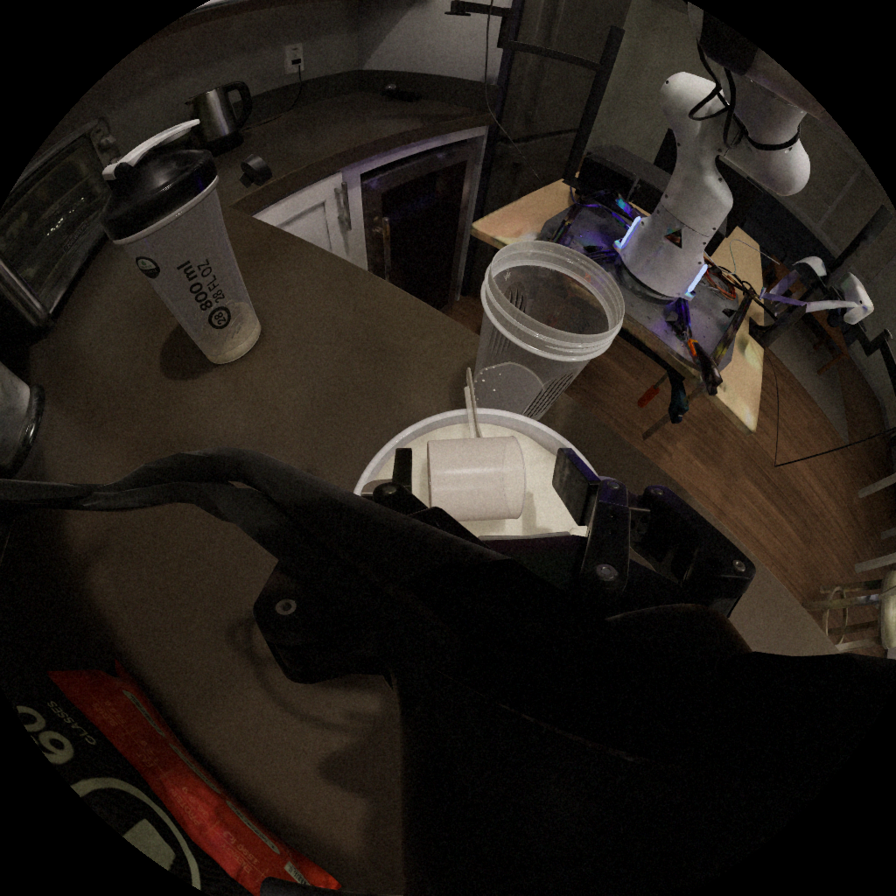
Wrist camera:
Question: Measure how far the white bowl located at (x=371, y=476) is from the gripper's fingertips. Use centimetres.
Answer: 6.9

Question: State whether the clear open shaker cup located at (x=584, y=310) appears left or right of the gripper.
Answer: right

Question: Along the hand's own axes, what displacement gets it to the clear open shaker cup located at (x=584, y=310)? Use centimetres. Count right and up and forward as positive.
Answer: 9.0, 7.6, 9.0

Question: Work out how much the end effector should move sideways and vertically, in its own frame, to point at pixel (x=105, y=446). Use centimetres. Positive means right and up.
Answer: -38.0, -2.2

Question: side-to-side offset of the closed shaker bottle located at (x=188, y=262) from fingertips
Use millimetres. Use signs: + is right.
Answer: -202

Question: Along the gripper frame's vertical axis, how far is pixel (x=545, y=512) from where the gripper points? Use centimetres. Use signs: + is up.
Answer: -4.5

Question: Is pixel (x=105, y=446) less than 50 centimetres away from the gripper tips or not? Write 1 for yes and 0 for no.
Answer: 1

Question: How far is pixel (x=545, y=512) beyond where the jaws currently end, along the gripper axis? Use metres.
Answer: 0.016

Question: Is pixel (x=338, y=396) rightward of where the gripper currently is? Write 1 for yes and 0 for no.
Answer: 0

